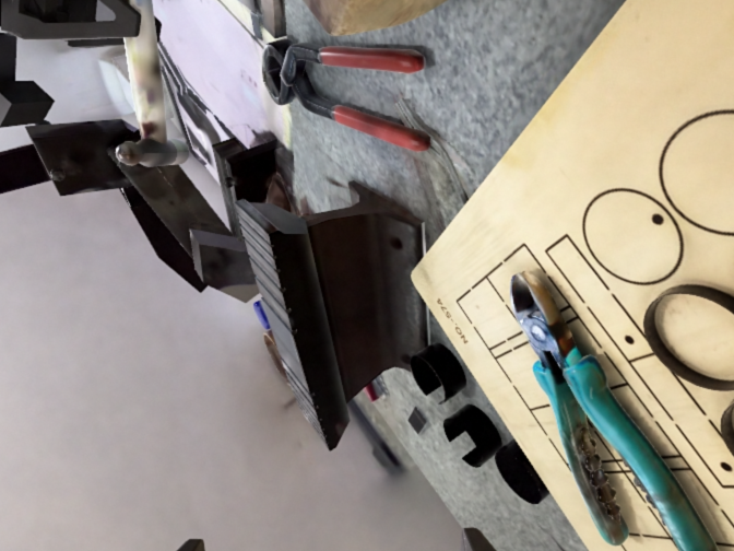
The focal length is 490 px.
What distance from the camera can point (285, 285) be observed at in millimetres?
339

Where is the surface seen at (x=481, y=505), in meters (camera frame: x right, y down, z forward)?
(0.116, 0.235, 0.505)

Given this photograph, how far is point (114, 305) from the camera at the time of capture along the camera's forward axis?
2.488 ft

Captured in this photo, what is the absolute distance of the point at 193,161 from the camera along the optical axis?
0.96 m

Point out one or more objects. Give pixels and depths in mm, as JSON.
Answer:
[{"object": "dark ribbed block", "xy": [356, 277], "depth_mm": 406}, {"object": "grey frayed strand", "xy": [400, 108], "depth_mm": 318}, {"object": "black ring", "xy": [431, 364], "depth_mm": 406}, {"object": "teal handled pliers", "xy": [570, 379], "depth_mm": 248}]

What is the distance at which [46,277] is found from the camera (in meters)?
0.78

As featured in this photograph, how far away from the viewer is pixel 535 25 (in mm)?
218

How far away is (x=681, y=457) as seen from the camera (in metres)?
0.23

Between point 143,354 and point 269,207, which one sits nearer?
point 269,207

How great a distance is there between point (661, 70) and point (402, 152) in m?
0.20

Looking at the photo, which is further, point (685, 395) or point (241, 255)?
point (241, 255)

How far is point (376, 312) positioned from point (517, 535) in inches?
9.83

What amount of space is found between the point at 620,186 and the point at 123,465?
0.65 m

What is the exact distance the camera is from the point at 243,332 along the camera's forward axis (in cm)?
74.8

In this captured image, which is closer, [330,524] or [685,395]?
[685,395]

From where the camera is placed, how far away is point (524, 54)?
22.9 cm

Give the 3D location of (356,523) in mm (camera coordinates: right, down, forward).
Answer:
(-13, 304, 605)

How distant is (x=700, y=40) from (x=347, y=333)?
1.079ft
